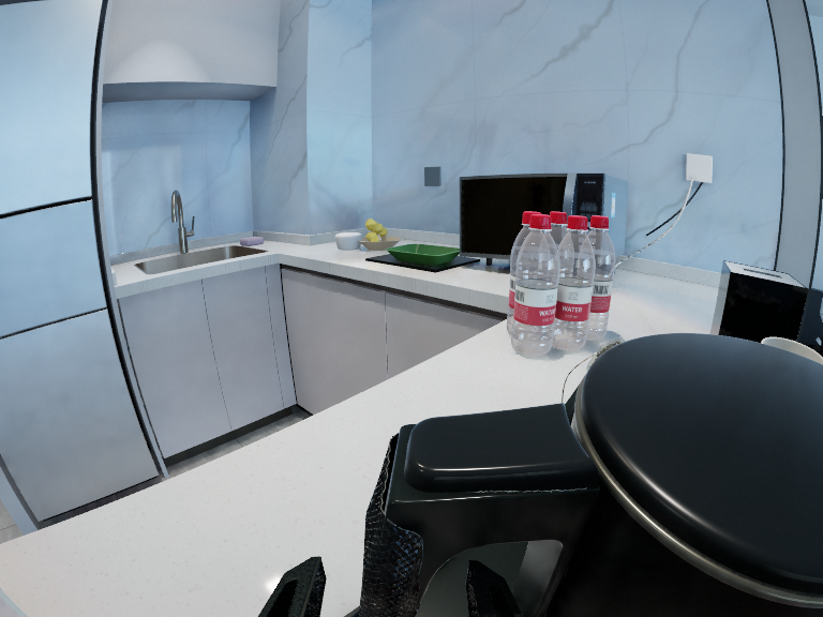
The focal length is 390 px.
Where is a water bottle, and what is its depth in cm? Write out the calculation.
Pixel: (539, 319)
Edges: (530, 355), (541, 229)
Apparent size = √((541 - 530)² + (355 - 229)²) = 126 px
Real size ≈ 17.8 cm
Depth = focal length × real size / apparent size = 390 × 17.8 / 126 = 55.1 cm
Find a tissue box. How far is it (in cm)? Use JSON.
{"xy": [741, 269], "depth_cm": 44.7}
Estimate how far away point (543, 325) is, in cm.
52.8
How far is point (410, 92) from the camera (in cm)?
158.0
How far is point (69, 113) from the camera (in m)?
0.77
